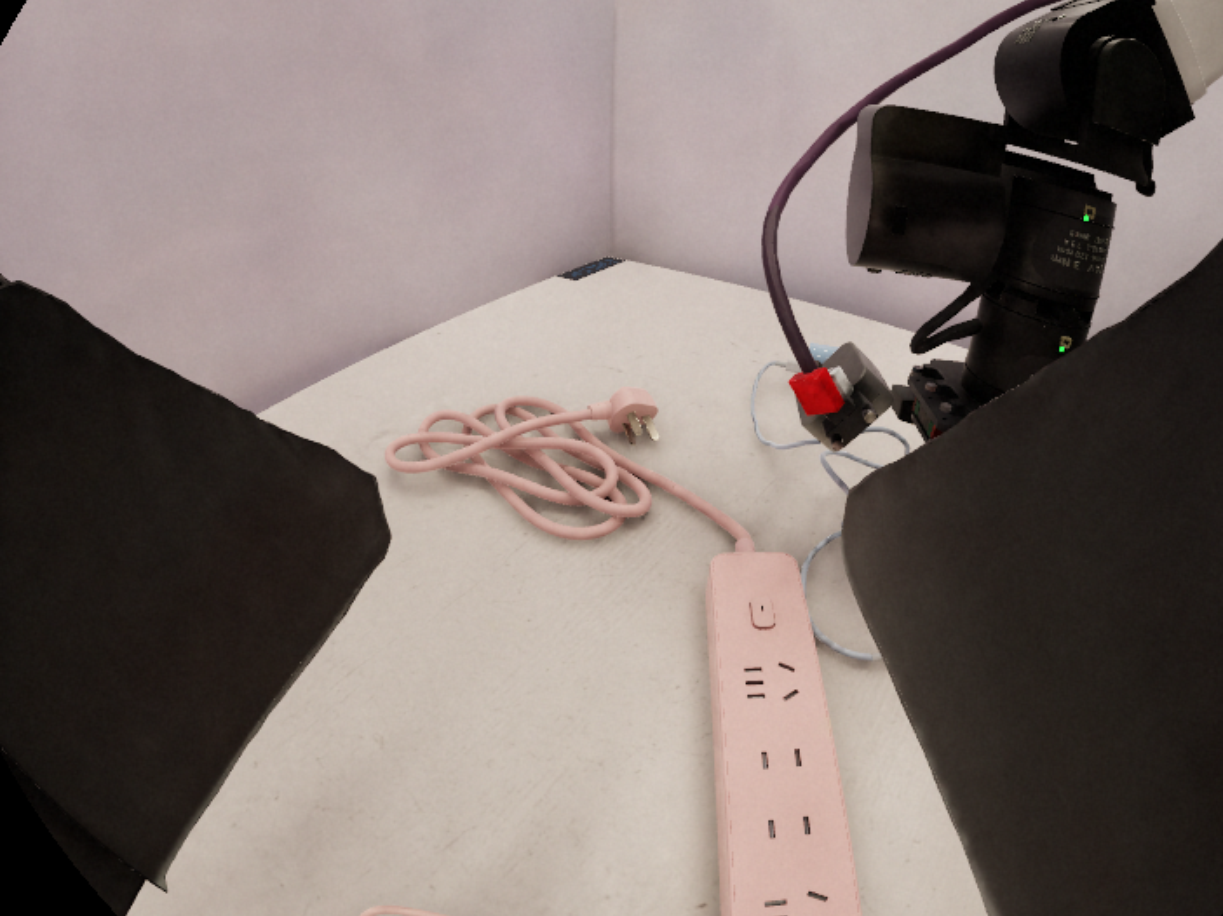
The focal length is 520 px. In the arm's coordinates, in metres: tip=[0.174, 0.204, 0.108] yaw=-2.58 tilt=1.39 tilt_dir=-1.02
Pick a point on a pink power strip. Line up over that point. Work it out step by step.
Pink power strip: pixel (765, 772)
Going straight down, the gripper lands at: (631, 806)
Error right in the image ~ 0.050 m
Error up in the image ~ 0.006 m
Image right, in the arm's axes = (cos(yaw), sin(yaw)) = (cos(-2.58), sin(-2.58)) = (-0.846, -0.533)
Image up, in the arm's axes = (-sin(yaw), cos(yaw)) = (0.533, -0.846)
Move = error right * image right + error up * image up = 0.050 * (-0.846, -0.533) + 0.006 * (0.533, -0.846) = (-0.039, -0.032) m
Target = tip + move = (0.174, 0.204) + (-0.039, -0.032) = (0.135, 0.172) m
Length of the move = sqrt((-0.039)**2 + (-0.032)**2) = 0.050 m
Lined up to begin with (within 0.02 m)? 0.050 >= 0.02, so no
